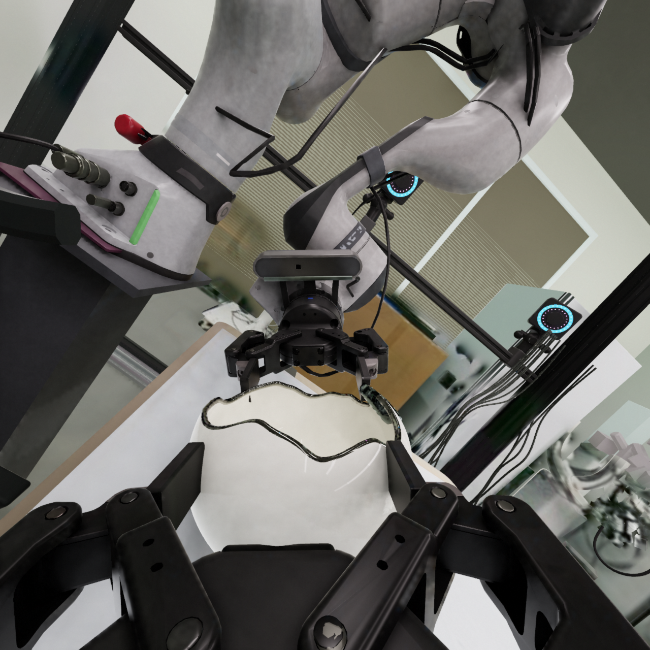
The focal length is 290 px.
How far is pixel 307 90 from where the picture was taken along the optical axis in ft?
1.364

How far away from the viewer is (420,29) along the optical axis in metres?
0.380

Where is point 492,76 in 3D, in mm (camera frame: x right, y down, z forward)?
(228, -338, 399)

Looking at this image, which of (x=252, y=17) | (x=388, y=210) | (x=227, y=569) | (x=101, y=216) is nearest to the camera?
(x=227, y=569)

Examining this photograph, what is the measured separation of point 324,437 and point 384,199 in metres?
1.009

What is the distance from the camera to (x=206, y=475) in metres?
0.133

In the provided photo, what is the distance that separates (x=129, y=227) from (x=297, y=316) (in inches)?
9.93

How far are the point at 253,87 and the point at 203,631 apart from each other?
0.453 meters

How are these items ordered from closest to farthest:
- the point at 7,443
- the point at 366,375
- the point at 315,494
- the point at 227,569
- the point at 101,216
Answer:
the point at 227,569 → the point at 315,494 → the point at 366,375 → the point at 101,216 → the point at 7,443

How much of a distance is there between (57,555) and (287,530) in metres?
0.073

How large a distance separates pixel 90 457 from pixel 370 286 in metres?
0.360

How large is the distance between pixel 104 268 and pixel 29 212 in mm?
88

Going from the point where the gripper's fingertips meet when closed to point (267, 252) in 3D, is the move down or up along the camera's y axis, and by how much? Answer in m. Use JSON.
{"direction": "up", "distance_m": 0.148}

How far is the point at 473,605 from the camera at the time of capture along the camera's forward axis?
0.952ft

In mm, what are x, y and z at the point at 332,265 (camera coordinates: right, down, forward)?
(9, -67, 329)

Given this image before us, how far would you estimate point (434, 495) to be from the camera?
0.093 meters

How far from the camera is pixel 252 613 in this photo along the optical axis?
61 mm

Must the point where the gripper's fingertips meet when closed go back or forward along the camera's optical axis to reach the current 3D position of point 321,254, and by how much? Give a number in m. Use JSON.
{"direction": "forward", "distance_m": 0.172}

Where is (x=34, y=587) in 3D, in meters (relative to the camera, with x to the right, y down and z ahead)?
(-0.082, 0.074, 0.082)

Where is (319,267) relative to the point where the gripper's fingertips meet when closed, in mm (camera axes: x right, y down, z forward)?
(8, -128, 176)

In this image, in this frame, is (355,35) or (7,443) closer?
(355,35)

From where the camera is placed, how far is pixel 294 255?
12.74 inches

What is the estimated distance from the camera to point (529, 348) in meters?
1.172

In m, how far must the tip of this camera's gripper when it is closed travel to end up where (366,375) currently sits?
0.090

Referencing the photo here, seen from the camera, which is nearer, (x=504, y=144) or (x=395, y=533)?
(x=395, y=533)

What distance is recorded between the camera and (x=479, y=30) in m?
0.402

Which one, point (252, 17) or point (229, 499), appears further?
point (252, 17)
